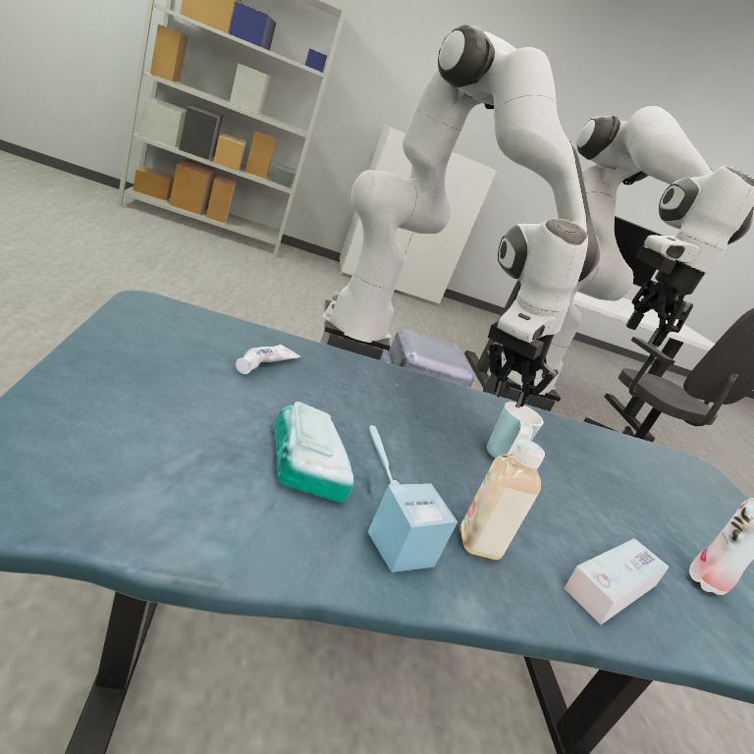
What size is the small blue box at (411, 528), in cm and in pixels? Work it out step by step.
Actual size ≈ 12.8 cm
Opposite edges: (392, 572), (431, 484)
Size in pixels = sqrt((431 - 392)^2 + (572 - 484)^2) = 96 px
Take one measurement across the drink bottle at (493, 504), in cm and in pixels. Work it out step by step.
Actual size ≈ 7.4 cm
Opposite edges: (475, 495), (523, 520)
Size in pixels = sqrt((523 - 475)^2 + (520 - 495)^2) = 54 px
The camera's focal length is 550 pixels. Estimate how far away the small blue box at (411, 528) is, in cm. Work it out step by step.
Depth = focal length * actual size / size in pixels = 550 * 12.8 / 96 = 73.3 cm
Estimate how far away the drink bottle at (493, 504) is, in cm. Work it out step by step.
Depth = focal length * actual size / size in pixels = 550 * 7.4 / 54 = 75.4 cm
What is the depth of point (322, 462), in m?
0.767
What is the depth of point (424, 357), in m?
1.433
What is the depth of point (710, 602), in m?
0.902
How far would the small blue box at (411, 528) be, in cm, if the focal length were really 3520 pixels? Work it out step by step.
Depth = focal length * actual size / size in pixels = 3520 * 12.8 / 96 = 469.3 cm
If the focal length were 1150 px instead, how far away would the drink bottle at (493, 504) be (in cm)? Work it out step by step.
Depth = focal length * actual size / size in pixels = 1150 * 7.4 / 54 = 157.6 cm
